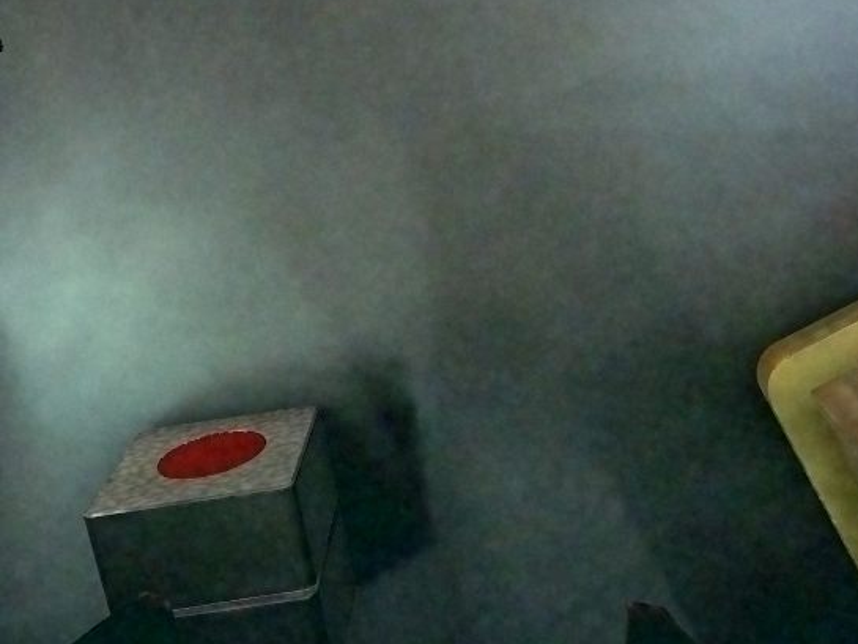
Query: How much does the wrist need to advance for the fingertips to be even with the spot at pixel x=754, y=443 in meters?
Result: The spot at pixel x=754, y=443: 0.072 meters.
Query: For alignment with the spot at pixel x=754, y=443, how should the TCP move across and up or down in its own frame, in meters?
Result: You'd move 0.065 meters right and 0.016 meters down.
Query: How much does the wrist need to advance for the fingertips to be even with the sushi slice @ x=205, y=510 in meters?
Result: The sushi slice @ x=205, y=510: 0.034 meters.
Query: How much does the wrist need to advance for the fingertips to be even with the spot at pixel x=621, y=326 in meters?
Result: The spot at pixel x=621, y=326: 0.076 meters.
